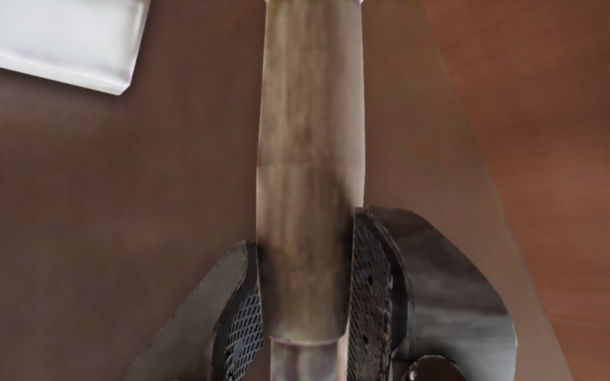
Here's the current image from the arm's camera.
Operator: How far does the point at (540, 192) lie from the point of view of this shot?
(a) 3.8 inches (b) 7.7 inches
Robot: (b) 7.7 inches
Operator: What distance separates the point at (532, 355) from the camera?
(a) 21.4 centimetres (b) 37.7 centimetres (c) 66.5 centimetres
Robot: (a) 21.4 centimetres
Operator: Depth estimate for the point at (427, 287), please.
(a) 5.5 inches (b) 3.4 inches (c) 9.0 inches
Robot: (b) 3.4 inches
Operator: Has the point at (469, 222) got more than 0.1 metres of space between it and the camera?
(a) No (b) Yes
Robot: (b) Yes
